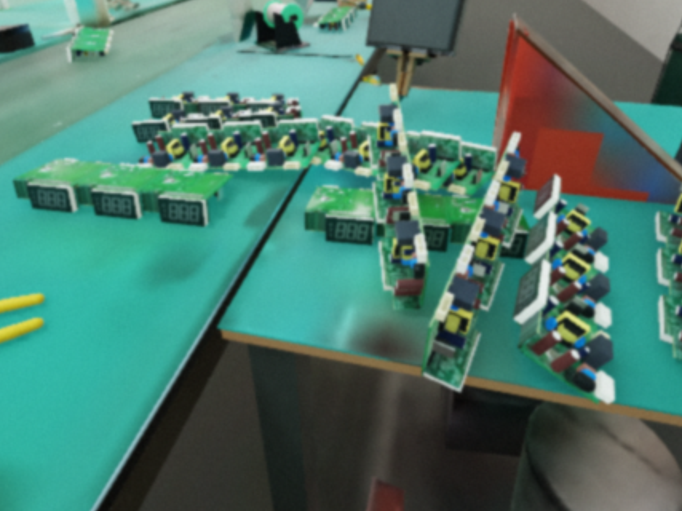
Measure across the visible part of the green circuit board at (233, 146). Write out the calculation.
Real span ≈ 21.0 cm
Edge pixels: (148, 149), (320, 143)
Apparent span = √((320 − 148)² + (149 − 143)²) = 172 px
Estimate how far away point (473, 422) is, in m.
0.952
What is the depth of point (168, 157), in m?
0.536
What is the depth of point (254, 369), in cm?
39.6
